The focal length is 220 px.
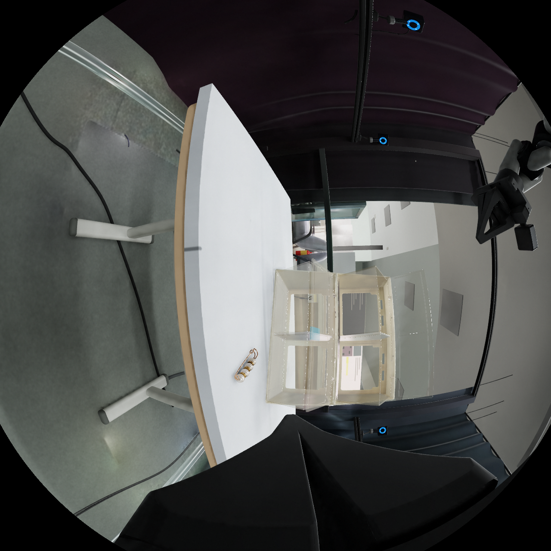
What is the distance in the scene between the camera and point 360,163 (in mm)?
1334

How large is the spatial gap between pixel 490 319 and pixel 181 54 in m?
2.719

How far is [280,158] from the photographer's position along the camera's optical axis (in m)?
1.480

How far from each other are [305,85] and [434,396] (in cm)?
245.5

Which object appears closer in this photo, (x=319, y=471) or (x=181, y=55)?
(x=319, y=471)

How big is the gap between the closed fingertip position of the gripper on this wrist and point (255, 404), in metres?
0.265

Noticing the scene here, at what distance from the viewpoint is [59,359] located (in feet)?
1.344

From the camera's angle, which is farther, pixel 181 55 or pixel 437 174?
pixel 437 174

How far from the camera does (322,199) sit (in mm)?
1558

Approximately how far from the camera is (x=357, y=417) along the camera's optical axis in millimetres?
1325

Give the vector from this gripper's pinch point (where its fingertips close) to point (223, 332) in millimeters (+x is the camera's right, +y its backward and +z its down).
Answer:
(-61, -143, -4)

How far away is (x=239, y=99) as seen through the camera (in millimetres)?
1046

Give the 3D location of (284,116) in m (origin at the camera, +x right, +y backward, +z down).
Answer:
(0.062, -1.226, -1.114)

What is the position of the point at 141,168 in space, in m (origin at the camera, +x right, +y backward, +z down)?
(-0.631, -0.791, -0.506)

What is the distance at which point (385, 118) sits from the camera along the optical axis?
1161 millimetres

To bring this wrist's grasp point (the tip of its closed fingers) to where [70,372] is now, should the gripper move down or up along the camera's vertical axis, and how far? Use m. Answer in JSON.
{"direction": "down", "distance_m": 0.267}

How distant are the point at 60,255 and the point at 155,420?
0.863m

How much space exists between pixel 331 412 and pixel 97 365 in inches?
62.25

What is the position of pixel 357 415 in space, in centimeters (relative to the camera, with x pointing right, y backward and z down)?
(63.5, -133.6, 107.6)

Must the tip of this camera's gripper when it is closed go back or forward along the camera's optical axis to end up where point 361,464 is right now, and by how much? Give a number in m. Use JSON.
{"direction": "back", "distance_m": 0.053}

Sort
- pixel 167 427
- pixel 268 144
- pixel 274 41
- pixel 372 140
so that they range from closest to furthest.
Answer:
1. pixel 274 41
2. pixel 167 427
3. pixel 372 140
4. pixel 268 144

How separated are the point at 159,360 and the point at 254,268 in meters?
0.911

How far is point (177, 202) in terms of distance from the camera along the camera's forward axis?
7.49 inches

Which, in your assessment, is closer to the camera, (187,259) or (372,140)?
(187,259)

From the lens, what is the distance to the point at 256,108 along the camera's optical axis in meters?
1.146

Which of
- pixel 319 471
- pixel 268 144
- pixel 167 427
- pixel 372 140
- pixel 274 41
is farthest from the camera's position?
pixel 268 144

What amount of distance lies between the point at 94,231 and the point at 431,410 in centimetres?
236.4
